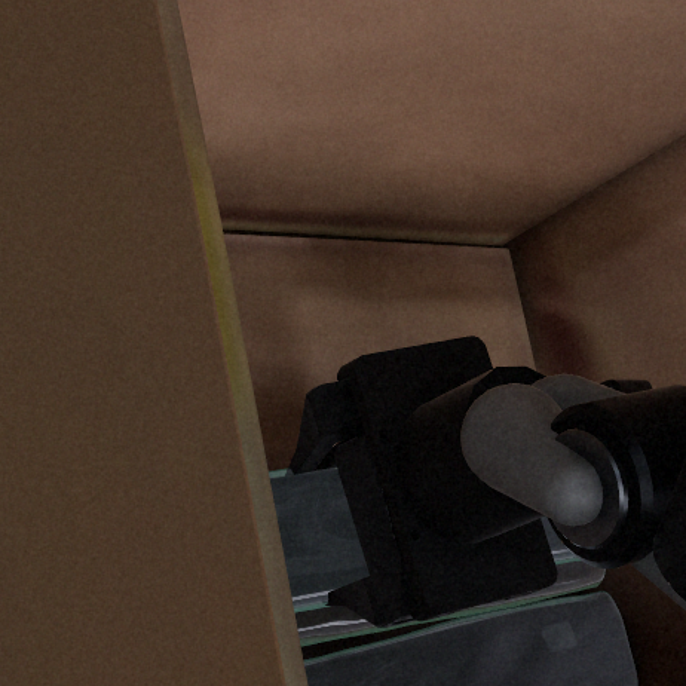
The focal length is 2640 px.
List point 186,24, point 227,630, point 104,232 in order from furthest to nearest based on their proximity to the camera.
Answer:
1. point 186,24
2. point 104,232
3. point 227,630

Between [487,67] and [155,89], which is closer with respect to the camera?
[155,89]

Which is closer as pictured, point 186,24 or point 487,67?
point 186,24

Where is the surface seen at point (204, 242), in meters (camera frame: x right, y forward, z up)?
(-0.029, 0.545, 0.021)

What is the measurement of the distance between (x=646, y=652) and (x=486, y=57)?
1.002ft

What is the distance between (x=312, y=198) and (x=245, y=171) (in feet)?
0.187

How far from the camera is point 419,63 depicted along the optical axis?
1.082 meters

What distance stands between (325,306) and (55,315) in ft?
2.075

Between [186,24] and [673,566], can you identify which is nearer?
[673,566]

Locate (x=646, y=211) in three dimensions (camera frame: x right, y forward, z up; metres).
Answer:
(0.142, 1.240, 0.062)

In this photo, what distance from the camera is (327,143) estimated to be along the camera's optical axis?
1144mm

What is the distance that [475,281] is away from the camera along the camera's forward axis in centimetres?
128.6

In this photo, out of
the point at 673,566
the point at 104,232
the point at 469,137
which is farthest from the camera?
the point at 469,137

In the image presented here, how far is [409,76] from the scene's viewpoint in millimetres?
1094

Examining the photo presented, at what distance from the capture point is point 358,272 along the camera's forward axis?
124.2 centimetres

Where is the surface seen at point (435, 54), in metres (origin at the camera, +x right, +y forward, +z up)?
(0.038, 1.077, 0.118)

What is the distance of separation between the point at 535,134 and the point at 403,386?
21.9 centimetres

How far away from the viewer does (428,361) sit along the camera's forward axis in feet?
3.339

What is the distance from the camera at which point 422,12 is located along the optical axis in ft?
3.386

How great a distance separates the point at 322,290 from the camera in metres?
1.225

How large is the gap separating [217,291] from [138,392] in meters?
0.035

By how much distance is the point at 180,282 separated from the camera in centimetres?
55.2

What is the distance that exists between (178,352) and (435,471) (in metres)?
0.430
